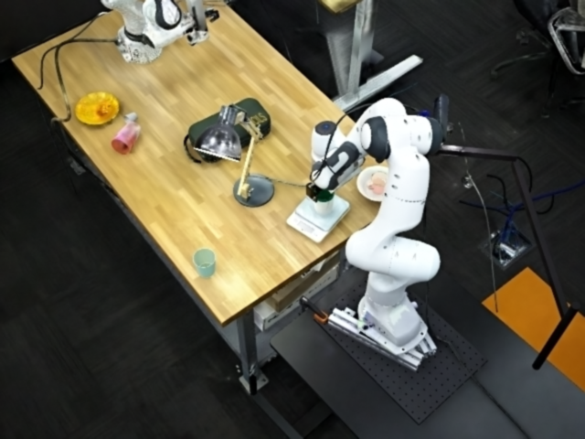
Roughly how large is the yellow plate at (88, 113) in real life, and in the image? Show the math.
Real size ≈ 16.7 cm
Opposite edges: (76, 108), (118, 108)
Size in pixels = 118 - 76 = 42 px
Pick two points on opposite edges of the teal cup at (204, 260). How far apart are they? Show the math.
Real size ≈ 9.8 cm
Opposite edges: (204, 248), (204, 277)
Size in pixels = 277 - 248 = 29 px
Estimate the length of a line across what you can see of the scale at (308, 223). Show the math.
Real size ≈ 15.7 cm
Opposite edges: (302, 200), (334, 227)
Size in pixels = √((334 - 302)² + (227 - 200)²) = 42 px
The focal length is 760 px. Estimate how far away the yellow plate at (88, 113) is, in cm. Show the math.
Depth = focal length × real size / size in pixels = 760 × 16.7 / 42 = 302.2 cm
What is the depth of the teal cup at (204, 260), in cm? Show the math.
Depth = focal length × real size / size in pixels = 760 × 9.8 / 29 = 256.8 cm
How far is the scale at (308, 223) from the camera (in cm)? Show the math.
Depth = focal length × real size / size in pixels = 760 × 15.7 / 42 = 284.1 cm
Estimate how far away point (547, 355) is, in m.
2.208
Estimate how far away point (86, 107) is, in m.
2.999
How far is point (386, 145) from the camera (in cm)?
192.2
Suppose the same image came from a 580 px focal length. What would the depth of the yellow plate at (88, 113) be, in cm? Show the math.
Depth = focal length × real size / size in pixels = 580 × 16.7 / 42 = 230.6 cm
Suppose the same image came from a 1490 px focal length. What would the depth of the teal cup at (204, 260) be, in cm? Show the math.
Depth = focal length × real size / size in pixels = 1490 × 9.8 / 29 = 503.5 cm
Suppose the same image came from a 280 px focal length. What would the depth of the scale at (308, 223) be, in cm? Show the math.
Depth = focal length × real size / size in pixels = 280 × 15.7 / 42 = 104.7 cm
